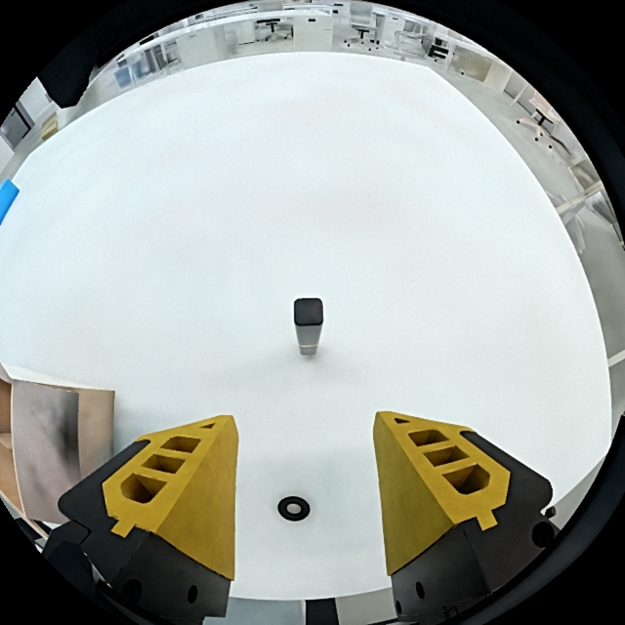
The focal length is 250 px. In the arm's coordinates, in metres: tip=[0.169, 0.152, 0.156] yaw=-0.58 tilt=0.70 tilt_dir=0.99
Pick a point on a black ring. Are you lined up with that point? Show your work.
Black ring: pixel (291, 500)
Spot straight below the gripper: (306, 405)
Offset right in the picture ≈ -0.015 m
Offset up in the picture ≈ -0.084 m
Picture right, in the arm's axes = (cos(yaw), sin(yaw)) = (cos(-0.58), sin(-0.58)) = (0.836, -0.548)
Picture up, in the arm's axes = (-sin(yaw), cos(yaw)) = (0.548, 0.836)
Move = offset right * picture right + offset up * picture up = -0.015 * (0.836, -0.548) + (-0.084) * (0.548, 0.836) = (-0.059, -0.062) m
New position = tip + move = (0.169, 0.152) + (-0.059, -0.062) = (0.110, 0.090) m
Length of the move = sqrt((-0.059)^2 + (-0.062)^2) = 0.086 m
Lined up (within 0.02 m)? 0.086 >= 0.02, so no
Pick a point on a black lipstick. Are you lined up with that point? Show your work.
Black lipstick: pixel (314, 319)
Spot straight below the gripper: (306, 405)
Offset right in the picture ≈ 0.006 m
Offset up in the picture ≈ 0.046 m
Picture right, in the arm's axes = (cos(yaw), sin(yaw)) = (cos(-0.58), sin(-0.58)) = (0.836, -0.548)
Picture up, in the arm's axes = (-sin(yaw), cos(yaw)) = (0.548, 0.836)
Move = offset right * picture right + offset up * picture up = 0.006 * (0.836, -0.548) + 0.046 * (0.548, 0.836) = (0.030, 0.035) m
New position = tip + move = (0.169, 0.152) + (0.030, 0.035) = (0.199, 0.187) m
Length of the move = sqrt(0.030^2 + 0.035^2) = 0.046 m
Lined up (within 0.02 m)? 0.046 >= 0.02, so no
